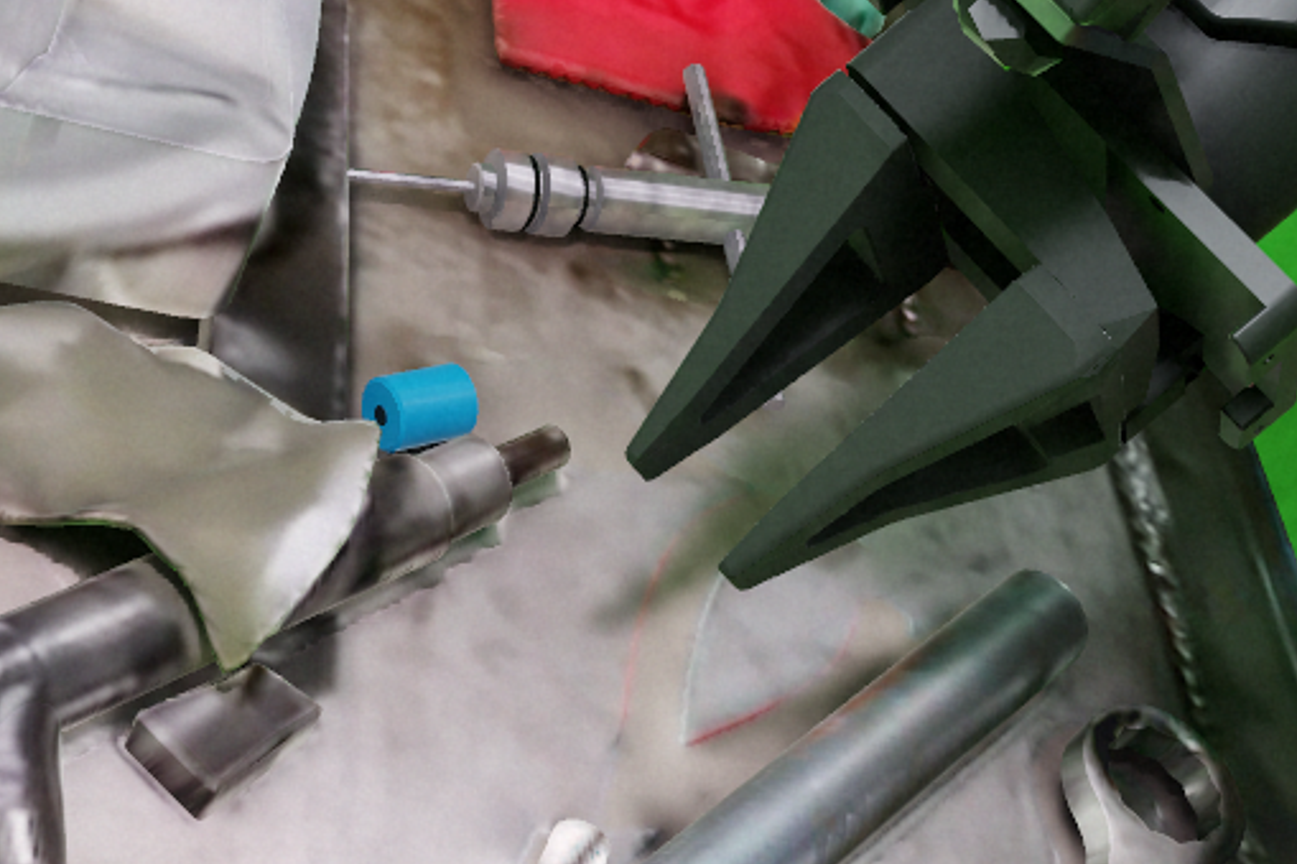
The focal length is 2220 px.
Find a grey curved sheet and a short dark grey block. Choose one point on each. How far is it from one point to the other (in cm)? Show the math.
Grey curved sheet: pixel (143, 442), depth ≈ 43.8 cm
Short dark grey block: pixel (235, 712), depth ≈ 41.5 cm
Offset in the image plane ≈ 5.6 cm
Depth offset = 43.8 − 41.5 = 2.3 cm
Distance = √(offset in the image plane² + depth offset²) = √(5.6² + 2.3²) = 6.1 cm
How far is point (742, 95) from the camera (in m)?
0.611
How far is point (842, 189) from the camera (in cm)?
38.4
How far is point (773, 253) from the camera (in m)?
0.391
